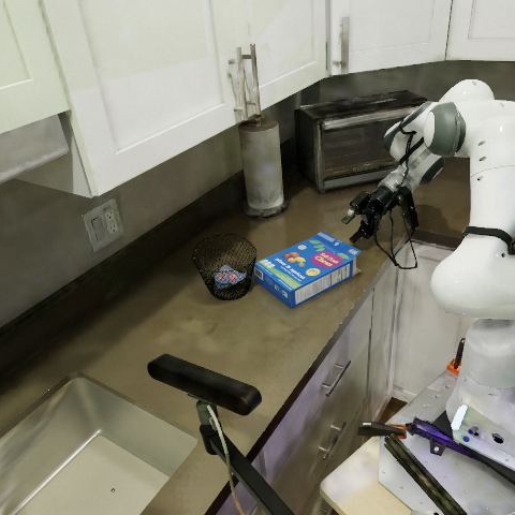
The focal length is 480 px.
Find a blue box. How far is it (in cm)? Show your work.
Pixel: (303, 283)
Edges: (266, 289), (351, 246)
Apparent size = sqrt((351 - 266)**2 + (289 - 246)**2) = 95 px
Physical size ~ 26.6 cm
Distance = focal length * physical size / apparent size = 480 * 26.6 / 95 = 134.4 cm
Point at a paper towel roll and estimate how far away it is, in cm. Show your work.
Pixel: (266, 177)
Edges: (258, 126), (266, 211)
Apparent size = sqrt((266 - 258)**2 + (211 - 126)**2) = 85 px
Physical size ~ 29.3 cm
Distance = focal length * physical size / apparent size = 480 * 29.3 / 85 = 165.5 cm
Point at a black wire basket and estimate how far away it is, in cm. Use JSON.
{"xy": [227, 298], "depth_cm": 129.7}
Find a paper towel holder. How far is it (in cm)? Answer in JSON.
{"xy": [276, 212], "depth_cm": 167.1}
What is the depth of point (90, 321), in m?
1.27
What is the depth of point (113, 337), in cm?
120.6
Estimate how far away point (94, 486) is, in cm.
110.7
